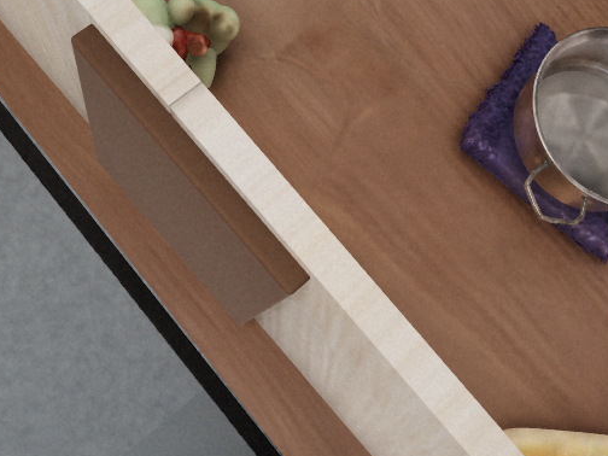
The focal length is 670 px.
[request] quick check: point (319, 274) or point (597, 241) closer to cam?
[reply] point (319, 274)
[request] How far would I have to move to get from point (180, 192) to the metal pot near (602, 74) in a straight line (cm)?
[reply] 28.7 cm
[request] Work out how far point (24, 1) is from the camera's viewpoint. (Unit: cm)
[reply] 29.2 cm
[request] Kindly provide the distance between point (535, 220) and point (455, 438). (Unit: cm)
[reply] 21.7 cm
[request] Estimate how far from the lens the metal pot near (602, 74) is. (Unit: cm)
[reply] 41.7 cm
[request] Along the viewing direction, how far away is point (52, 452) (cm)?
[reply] 97.3 cm
